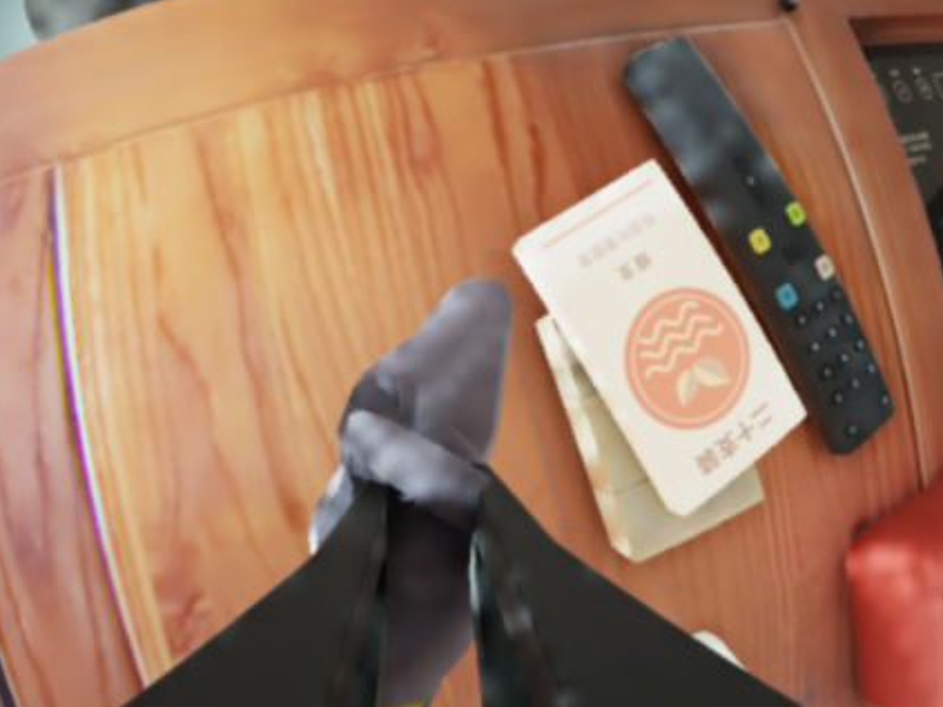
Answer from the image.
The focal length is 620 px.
With the gripper as reference, the beige cigarette packet located at column 623, row 491 sits to the right.
Measured along the approach axis, the fingertips are short of the black remote control located at column 685, row 108 by 14 centimetres.
In my own camera frame, to point at the beige cigarette packet located at column 623, row 491 I have to go down.
The forward offset of the beige cigarette packet located at column 623, row 491 from the gripper's fingertips along the gripper's axis is 5 centimetres.
Pointing the fingers straight at the black remote control located at column 685, row 108 calls for a shift of 10 centimetres right and 5 centimetres up.
